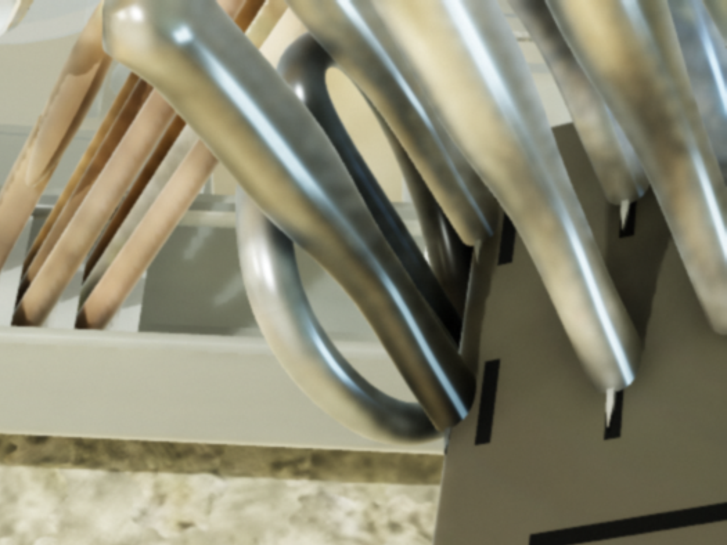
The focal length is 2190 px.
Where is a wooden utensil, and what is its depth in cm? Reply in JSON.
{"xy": [33, 177], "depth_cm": 52.9}
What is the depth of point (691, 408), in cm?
40.1
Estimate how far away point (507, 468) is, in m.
0.410
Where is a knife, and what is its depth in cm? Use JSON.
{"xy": [321, 206], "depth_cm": 39.1}
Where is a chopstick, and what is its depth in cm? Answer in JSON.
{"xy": [111, 281], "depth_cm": 54.5}
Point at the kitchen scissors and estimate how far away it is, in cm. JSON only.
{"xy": [309, 360], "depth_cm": 40.2}
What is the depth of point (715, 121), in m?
0.425
